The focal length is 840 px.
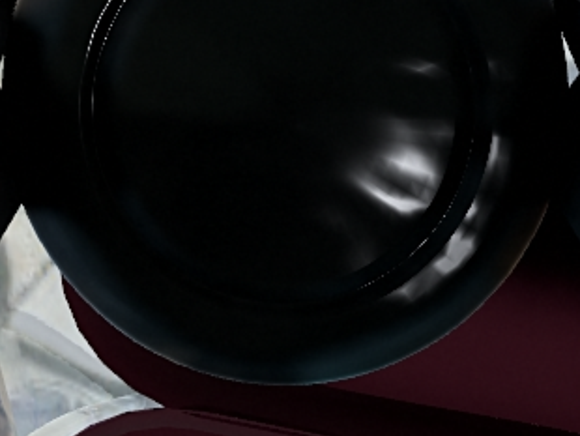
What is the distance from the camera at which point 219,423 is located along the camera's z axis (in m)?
0.194

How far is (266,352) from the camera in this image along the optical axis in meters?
0.093

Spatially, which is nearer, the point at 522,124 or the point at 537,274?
the point at 522,124

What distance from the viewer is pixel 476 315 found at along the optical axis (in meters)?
0.212

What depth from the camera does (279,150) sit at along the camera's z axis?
0.087 metres

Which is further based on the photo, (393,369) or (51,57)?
(393,369)

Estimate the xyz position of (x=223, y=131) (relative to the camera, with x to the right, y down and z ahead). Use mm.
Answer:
(-7, -9, 87)

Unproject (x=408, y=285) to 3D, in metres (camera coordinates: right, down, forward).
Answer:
(0.013, 0.007, 0.091)

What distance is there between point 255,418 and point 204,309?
10.9 cm

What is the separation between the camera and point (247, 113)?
87 millimetres

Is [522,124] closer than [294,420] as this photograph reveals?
Yes

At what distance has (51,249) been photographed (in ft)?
0.309

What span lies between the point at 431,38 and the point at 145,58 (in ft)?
0.095

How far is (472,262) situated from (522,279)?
0.412 ft

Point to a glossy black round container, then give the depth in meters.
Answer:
[262,184], 0.088 meters

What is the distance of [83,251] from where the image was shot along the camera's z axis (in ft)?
0.300

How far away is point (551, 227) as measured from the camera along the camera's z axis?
0.208 metres

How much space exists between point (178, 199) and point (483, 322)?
0.460ft
